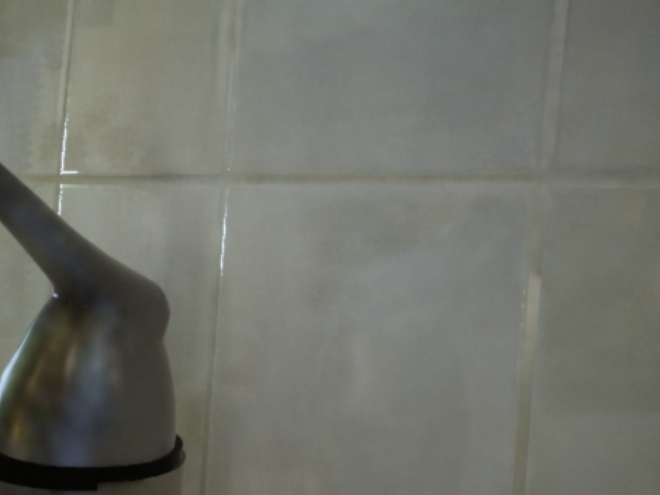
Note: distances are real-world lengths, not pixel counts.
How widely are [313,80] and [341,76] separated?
0.036 ft

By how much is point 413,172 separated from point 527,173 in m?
0.032

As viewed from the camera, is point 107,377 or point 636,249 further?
point 107,377

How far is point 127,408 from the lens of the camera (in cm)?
19.1

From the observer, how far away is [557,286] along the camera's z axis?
0.179 m

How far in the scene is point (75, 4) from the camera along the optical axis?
13.72 inches

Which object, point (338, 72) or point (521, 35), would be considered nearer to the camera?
point (521, 35)

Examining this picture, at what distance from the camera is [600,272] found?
17.2 cm

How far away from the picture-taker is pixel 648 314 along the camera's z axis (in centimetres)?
16.5

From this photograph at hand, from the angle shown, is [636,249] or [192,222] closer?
[636,249]

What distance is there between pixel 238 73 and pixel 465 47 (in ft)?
0.280

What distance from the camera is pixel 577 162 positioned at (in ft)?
0.585

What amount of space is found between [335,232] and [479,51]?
58 millimetres

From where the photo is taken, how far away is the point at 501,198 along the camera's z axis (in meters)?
0.191

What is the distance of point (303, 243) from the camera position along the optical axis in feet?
0.777

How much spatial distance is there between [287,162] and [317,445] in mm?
76

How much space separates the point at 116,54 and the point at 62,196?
6.2 cm

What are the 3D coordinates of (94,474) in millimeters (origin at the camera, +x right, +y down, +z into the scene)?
(-50, 48, 186)

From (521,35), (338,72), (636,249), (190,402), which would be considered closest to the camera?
(636,249)

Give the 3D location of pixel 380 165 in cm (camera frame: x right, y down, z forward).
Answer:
(1.2, -2.0, 21.8)

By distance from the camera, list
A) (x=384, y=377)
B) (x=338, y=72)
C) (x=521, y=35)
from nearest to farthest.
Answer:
(x=521, y=35), (x=384, y=377), (x=338, y=72)

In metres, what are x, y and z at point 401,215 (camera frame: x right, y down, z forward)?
(0.017, -0.007, 0.211)

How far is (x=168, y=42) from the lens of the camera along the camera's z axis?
0.294 meters
